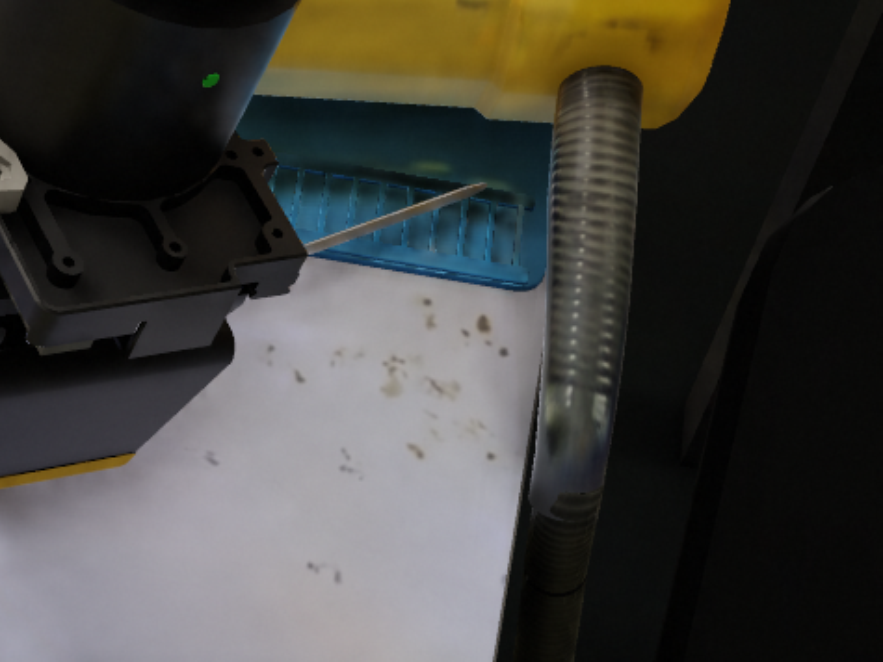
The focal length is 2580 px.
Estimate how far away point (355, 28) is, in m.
0.565
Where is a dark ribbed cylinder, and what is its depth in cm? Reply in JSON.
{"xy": [562, 547], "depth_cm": 56.5}
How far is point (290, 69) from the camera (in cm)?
58.0
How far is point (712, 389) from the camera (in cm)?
138.0
